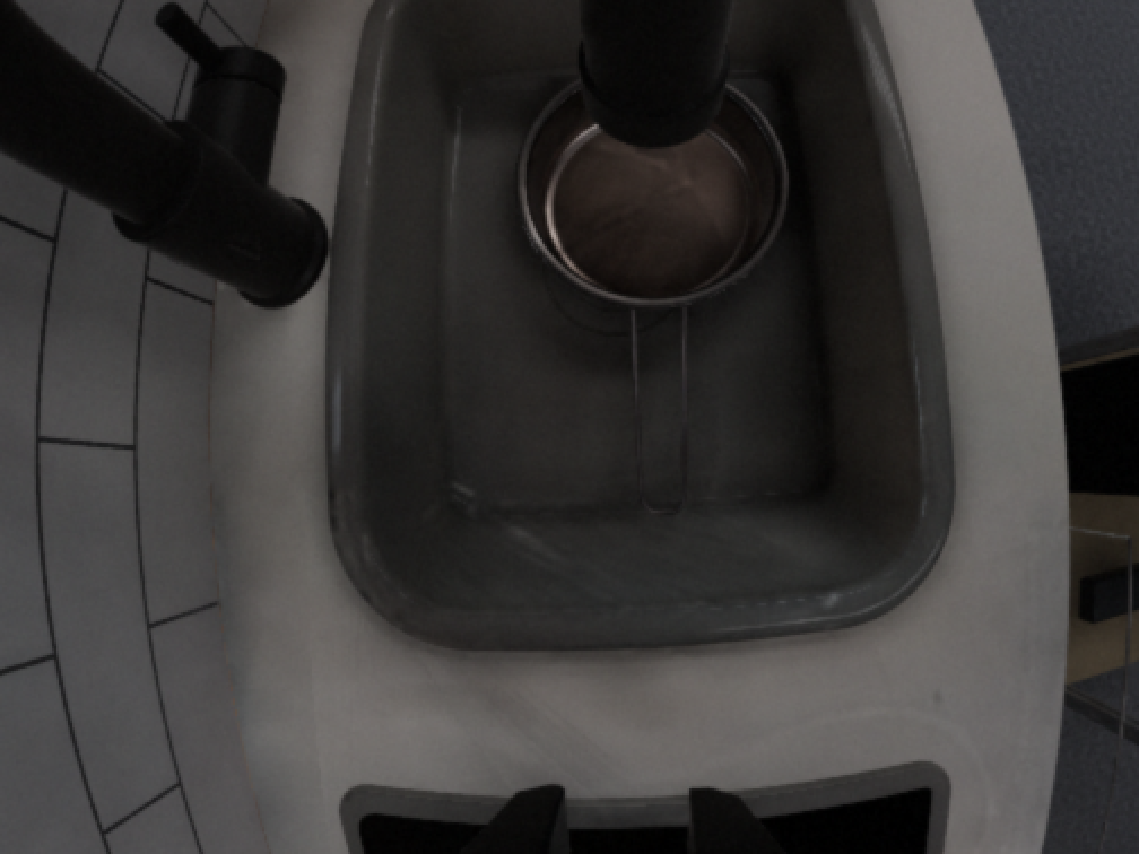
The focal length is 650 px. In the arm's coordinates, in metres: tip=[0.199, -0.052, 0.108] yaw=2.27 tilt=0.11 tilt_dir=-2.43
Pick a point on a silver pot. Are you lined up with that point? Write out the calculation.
Silver pot: at (710, 222)
Where the gripper would land: (629, 748)
Error right in the image ≈ 0.031 m
Error up in the image ≈ 0.177 m
Image right, in the arm's axes = (cos(yaw), sin(yaw)) = (cos(2.27), sin(2.27)) = (-0.644, 0.765)
Image up, in the arm's axes = (-sin(yaw), cos(yaw)) = (-0.765, -0.644)
Move = error right × image right + error up × image up = 0.031 × (-0.644, 0.765) + 0.177 × (-0.765, -0.644) = (-0.155, -0.090) m
New position = tip + move = (0.199, -0.052) + (-0.155, -0.090) = (0.044, -0.142) m
Distance to move = √((-0.155)² + (-0.090)²) = 0.179 m
Lined up (within 0.02 m)? 0.179 ≥ 0.02, so no
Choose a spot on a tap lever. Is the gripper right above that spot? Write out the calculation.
Tap lever: at (245, 68)
Where the gripper would land: (629, 748)
Error right in the image ≈ -0.105 m
Error up in the image ≈ 0.188 m
Image right, in the arm's axes = (cos(yaw), sin(yaw)) = (cos(2.27), sin(2.27)) = (-0.644, 0.765)
Image up, in the arm's axes = (-sin(yaw), cos(yaw)) = (-0.765, -0.644)
Move = error right × image right + error up × image up = -0.105 × (-0.644, 0.765) + 0.188 × (-0.765, -0.644) = (-0.076, -0.201) m
New position = tip + move = (0.199, -0.052) + (-0.076, -0.201) = (0.123, -0.253) m
Distance to move = √((-0.076)² + (-0.201)²) = 0.215 m
Lined up (within 0.02 m)? 0.215 ≥ 0.02, so no
